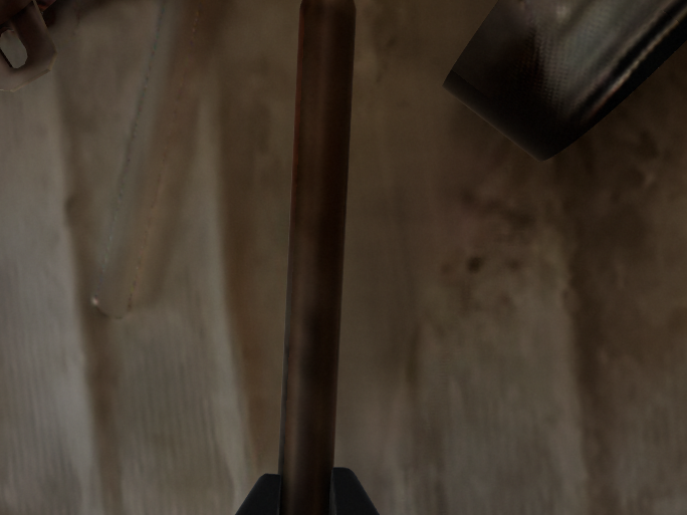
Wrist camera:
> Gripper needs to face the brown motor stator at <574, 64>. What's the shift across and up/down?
Slide 4.8 cm right and 6.3 cm up.
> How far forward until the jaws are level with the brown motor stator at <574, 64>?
Looks like 4.5 cm.
